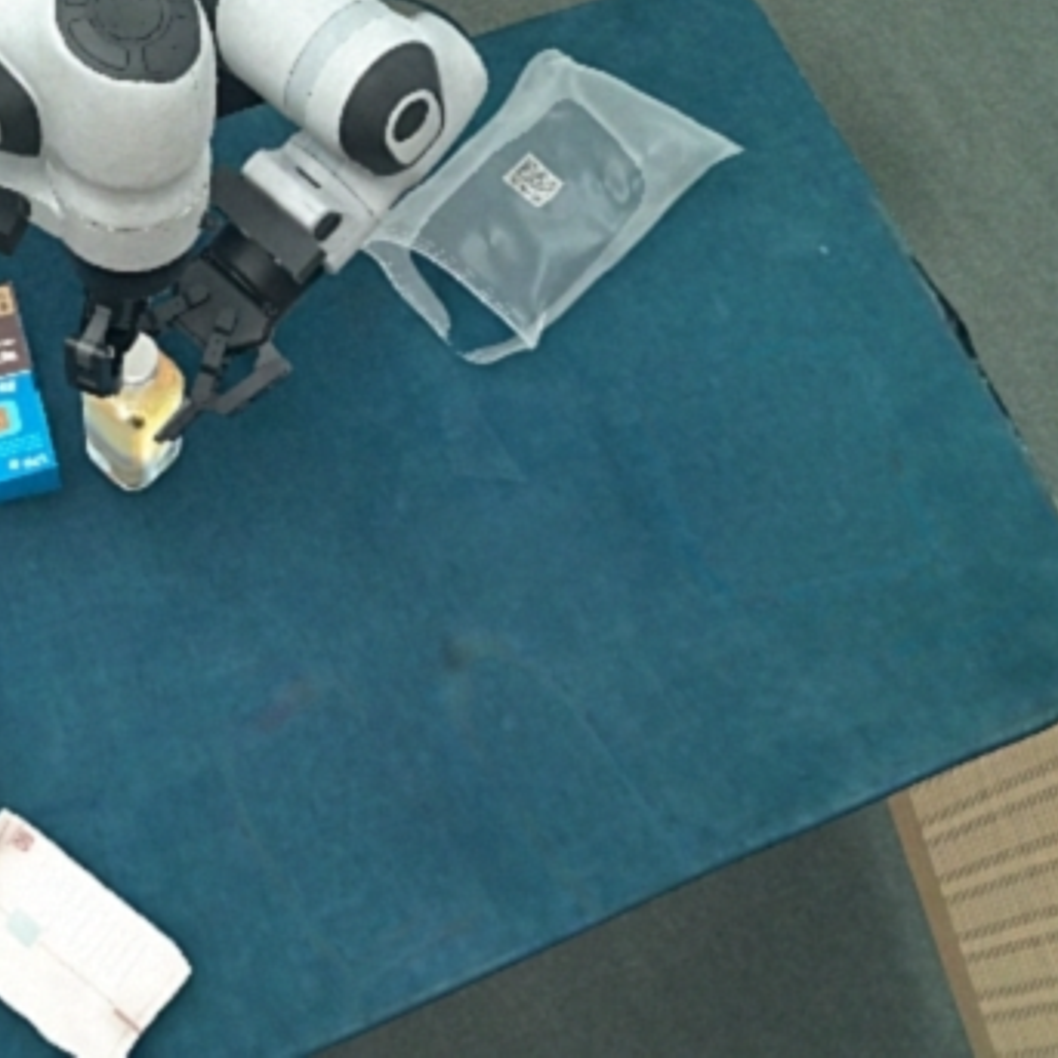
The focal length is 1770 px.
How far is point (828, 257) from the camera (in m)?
1.444
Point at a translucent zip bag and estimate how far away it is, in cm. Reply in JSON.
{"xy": [553, 186], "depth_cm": 136.7}
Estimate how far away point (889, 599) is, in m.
1.335
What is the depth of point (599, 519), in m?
1.343
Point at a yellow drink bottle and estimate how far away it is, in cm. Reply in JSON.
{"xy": [128, 433], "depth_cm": 121.2}
